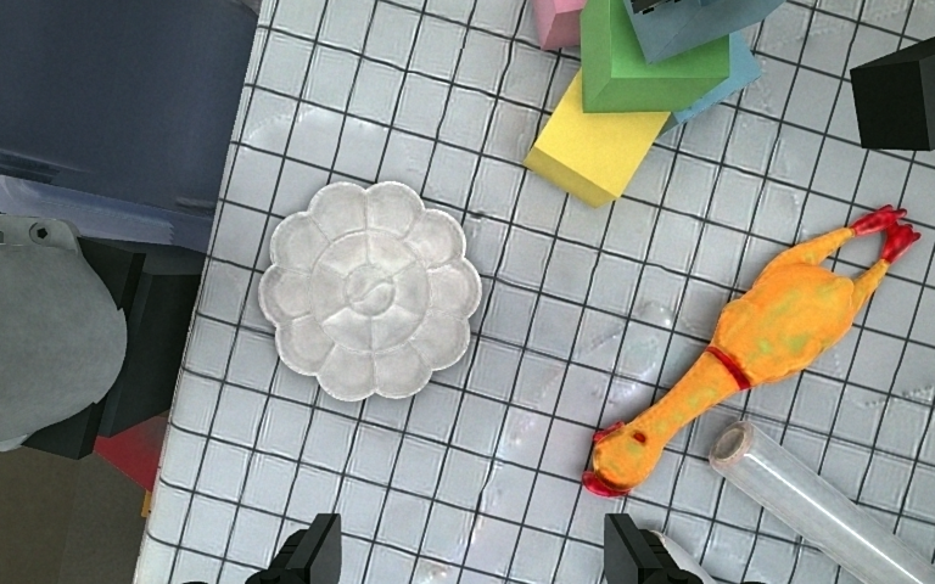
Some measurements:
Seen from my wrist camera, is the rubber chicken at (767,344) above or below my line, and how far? up 3.1 cm
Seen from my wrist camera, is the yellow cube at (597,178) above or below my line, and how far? up 15.0 cm
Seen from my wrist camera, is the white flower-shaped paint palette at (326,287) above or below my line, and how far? up 7.1 cm
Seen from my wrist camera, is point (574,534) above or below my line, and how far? down 13.7 cm
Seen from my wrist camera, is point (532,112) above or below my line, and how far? up 21.3 cm
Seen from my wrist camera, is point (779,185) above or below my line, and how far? up 15.5 cm
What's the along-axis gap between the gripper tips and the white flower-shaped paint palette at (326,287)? 27.8 cm
